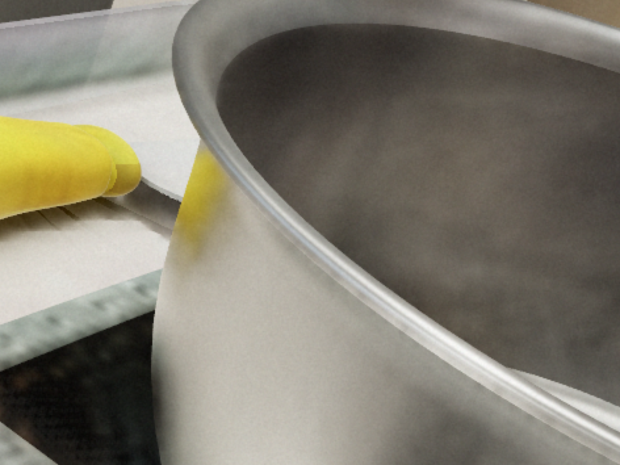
Range to the spot at pixel [459, 109]? (in cm) Round it. 19 centimeters
How far back from the lens is the spot at pixel [509, 76]? (in cm) Round it. 19 centimeters
What depth would a depth sensor at the camera report for the spot at pixel [93, 442]? (in cm) Round it. 17 centimeters
Compute the norm of the vector from the spot at pixel [346, 162] to the spot at pixel [93, 442]. (in cm) Round it. 5 centimeters
For this image, determine the depth of the spot at pixel [51, 352]. (in cm) Round it. 18 centimeters
How far apart are the spot at pixel [509, 76] and the spot at pixel [84, 284] in real space, point to point? (in cm) Round it. 6 centimeters
please estimate depth for the spot at pixel [376, 55]
(in cm) Round it. 18 centimeters
Quick sanity check: the spot at pixel [84, 284] more than 29 centimeters out from the camera? Answer yes or no. no
